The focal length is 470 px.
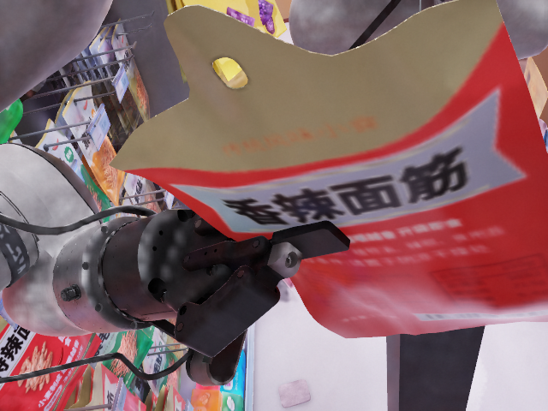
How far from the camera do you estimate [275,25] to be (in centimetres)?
134.1

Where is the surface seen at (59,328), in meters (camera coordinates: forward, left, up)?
(0.391, 0.179, -0.102)

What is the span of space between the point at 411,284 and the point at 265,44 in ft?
0.530

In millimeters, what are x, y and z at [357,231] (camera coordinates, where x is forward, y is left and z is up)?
(235, -42, -13)

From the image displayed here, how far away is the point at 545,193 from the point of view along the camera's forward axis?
192 mm

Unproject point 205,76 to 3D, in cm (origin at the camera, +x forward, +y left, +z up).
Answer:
(18.1, 2.7, 5.0)

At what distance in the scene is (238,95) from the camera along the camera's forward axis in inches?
7.14

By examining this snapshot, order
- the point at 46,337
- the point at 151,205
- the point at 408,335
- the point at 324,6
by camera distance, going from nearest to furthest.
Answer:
the point at 324,6 < the point at 46,337 < the point at 408,335 < the point at 151,205

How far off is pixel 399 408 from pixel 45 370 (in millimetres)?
739

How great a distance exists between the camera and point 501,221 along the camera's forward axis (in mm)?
209

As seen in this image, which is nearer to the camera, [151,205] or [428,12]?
[428,12]

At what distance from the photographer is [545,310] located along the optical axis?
0.864 feet

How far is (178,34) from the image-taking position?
16.6cm

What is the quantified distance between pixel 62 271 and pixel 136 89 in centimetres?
101.3

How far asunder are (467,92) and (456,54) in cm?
1.5

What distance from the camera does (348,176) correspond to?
0.200 meters

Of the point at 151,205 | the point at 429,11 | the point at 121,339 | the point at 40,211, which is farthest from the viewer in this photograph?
the point at 151,205

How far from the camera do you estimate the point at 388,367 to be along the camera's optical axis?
102.4cm

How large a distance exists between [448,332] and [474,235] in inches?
22.93

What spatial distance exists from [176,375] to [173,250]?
1194 mm

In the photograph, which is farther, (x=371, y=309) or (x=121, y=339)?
(x=121, y=339)

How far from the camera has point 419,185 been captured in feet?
0.642

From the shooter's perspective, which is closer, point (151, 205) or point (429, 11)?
point (429, 11)
